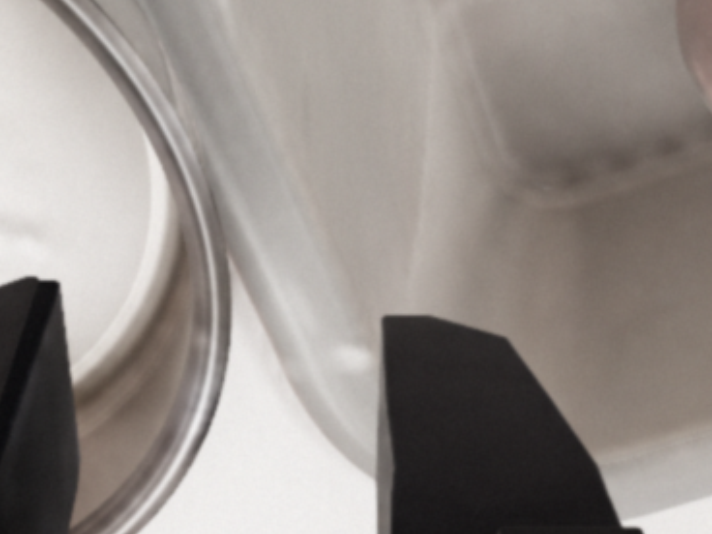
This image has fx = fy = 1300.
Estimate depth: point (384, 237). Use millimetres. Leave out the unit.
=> 188
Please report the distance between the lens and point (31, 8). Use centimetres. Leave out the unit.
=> 15.3
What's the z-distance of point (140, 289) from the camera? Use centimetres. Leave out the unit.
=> 17.1
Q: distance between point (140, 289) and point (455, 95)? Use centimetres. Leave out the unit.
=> 7.8
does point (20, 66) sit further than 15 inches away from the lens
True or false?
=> false
